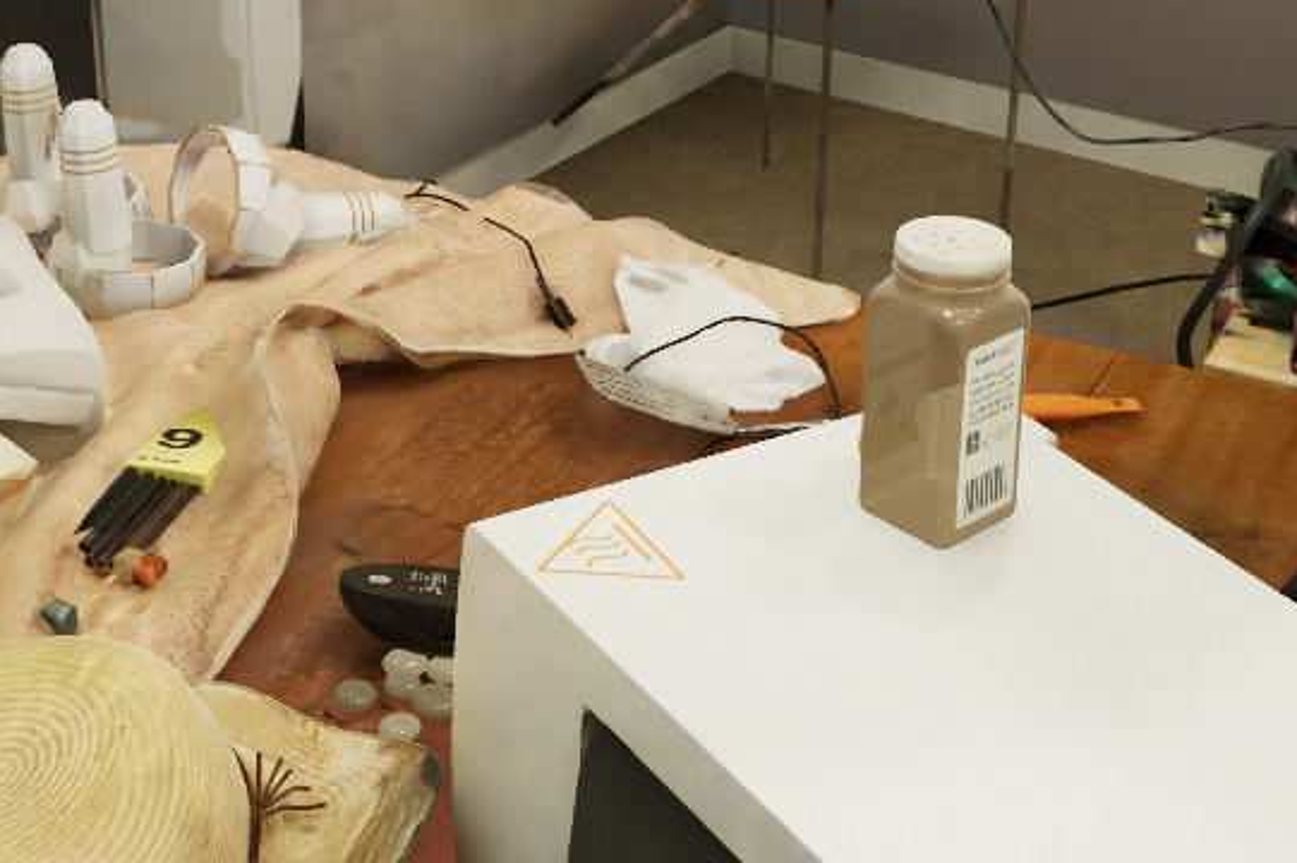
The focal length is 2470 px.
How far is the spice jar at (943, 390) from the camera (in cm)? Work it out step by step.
True size ≈ 11.3 cm
Edge pixels: (935, 548), (953, 216)
Size in pixels = √((953 − 935)² + (548 − 216)²) = 332 px
Distance from the camera = focal length × true size ÷ size in pixels = 2470 × 11.3 ÷ 332 = 84.1 cm
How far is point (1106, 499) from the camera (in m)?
0.873
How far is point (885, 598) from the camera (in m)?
0.812
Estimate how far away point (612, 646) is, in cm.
78.4
